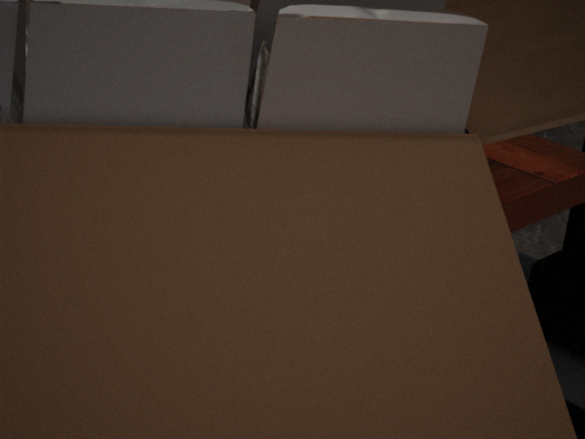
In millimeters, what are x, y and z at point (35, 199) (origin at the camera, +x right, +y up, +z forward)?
(-63, 5, 244)

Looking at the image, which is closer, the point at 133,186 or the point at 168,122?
the point at 133,186

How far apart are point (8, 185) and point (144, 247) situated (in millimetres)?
40

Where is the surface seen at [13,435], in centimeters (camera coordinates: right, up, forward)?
(-5.5, -4.3, 19.8)

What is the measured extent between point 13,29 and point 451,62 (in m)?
0.118

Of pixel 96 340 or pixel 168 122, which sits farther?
pixel 168 122

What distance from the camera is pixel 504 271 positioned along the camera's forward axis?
0.243 metres

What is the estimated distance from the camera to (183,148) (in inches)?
10.37

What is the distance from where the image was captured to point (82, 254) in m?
0.233

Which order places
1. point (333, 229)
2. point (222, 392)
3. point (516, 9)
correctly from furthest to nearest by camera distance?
point (516, 9) > point (333, 229) > point (222, 392)

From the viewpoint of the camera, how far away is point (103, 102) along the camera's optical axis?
0.268 metres

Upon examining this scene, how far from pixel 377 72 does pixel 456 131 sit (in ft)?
0.099

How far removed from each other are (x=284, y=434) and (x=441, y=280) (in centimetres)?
5.9

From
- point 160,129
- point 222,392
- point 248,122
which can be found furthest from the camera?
point 248,122

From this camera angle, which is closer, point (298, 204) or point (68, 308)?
point (68, 308)

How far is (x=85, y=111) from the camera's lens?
268mm

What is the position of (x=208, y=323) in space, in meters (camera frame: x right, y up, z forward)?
(-0.019, -0.023, 0.223)

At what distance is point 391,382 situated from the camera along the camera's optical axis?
0.216 metres

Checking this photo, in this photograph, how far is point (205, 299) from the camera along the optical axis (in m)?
0.227

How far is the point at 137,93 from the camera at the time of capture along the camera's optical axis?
268 millimetres

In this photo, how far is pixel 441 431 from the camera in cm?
20.8

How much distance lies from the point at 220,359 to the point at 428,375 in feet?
0.150

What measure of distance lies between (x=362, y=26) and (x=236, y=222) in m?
0.064
